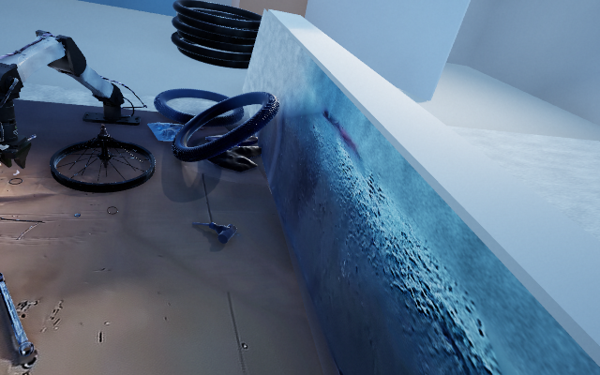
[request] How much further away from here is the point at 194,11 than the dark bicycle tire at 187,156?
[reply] 1.07 m.
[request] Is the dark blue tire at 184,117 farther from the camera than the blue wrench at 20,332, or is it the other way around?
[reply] The dark blue tire.
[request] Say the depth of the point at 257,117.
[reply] 1.23 m.
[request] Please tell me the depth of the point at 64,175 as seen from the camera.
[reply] 1.07 m.
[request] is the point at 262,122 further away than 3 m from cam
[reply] Nope.
